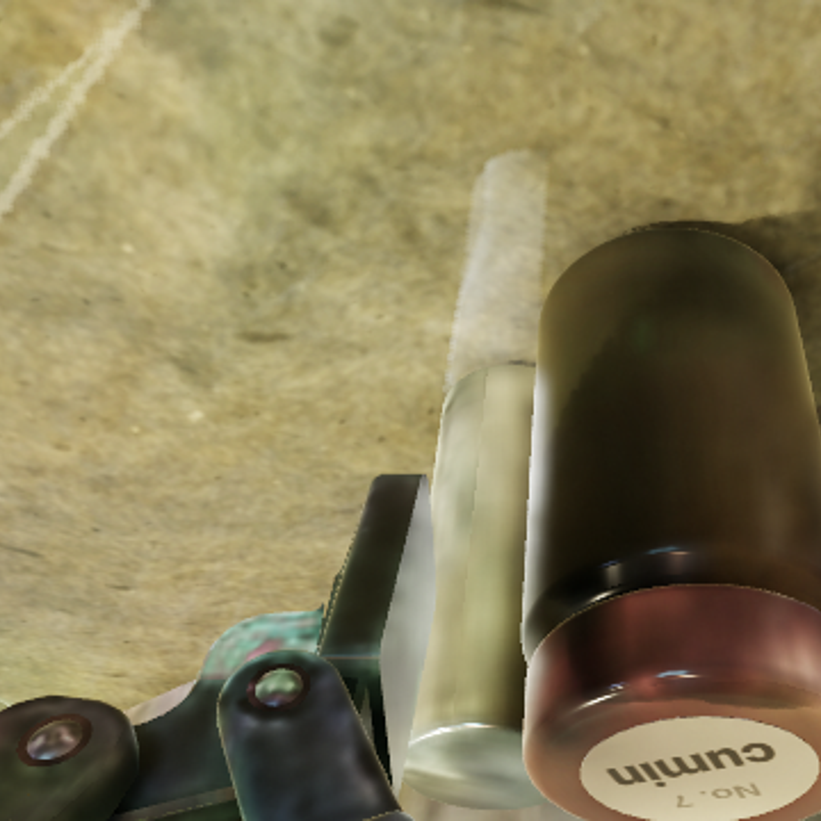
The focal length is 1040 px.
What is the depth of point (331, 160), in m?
0.174
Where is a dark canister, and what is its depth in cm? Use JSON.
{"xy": [703, 477], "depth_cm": 13.9}
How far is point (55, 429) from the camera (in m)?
0.222
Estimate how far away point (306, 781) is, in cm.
8.5
